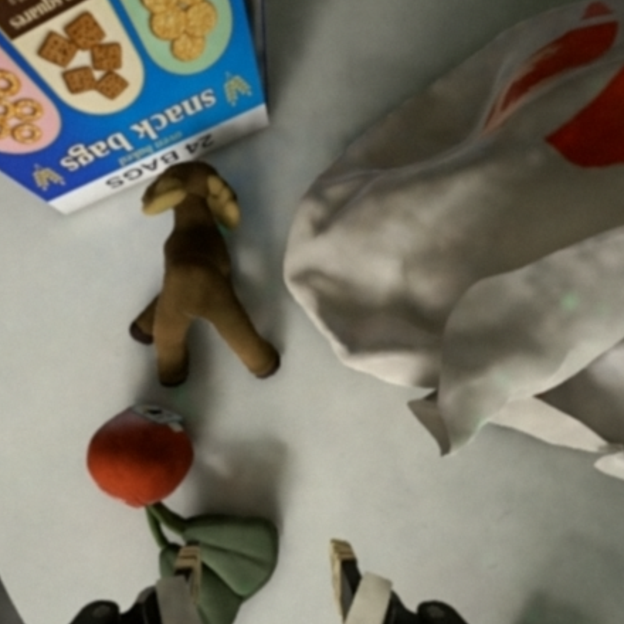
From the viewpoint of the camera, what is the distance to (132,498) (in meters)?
0.241

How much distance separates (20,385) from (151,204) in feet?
0.765

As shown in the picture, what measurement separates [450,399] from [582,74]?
0.585ft

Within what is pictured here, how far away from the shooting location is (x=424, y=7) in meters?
0.406

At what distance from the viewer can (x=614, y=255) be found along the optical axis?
0.166m

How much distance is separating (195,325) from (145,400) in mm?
84

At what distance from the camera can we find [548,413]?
0.271m

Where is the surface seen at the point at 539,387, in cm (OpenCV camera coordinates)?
(12.1, 4.3, 22.3)

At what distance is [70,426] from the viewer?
0.989 feet

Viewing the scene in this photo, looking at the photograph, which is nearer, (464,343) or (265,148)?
(464,343)

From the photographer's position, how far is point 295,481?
11.79 inches

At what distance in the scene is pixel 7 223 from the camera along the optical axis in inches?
13.56

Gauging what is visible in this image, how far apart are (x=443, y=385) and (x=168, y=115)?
1.019 ft

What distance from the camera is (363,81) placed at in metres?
0.386

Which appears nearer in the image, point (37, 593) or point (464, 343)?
point (464, 343)

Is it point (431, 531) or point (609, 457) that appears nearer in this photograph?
point (609, 457)

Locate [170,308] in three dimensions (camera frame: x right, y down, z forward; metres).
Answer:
(-0.113, -0.003, 0.253)
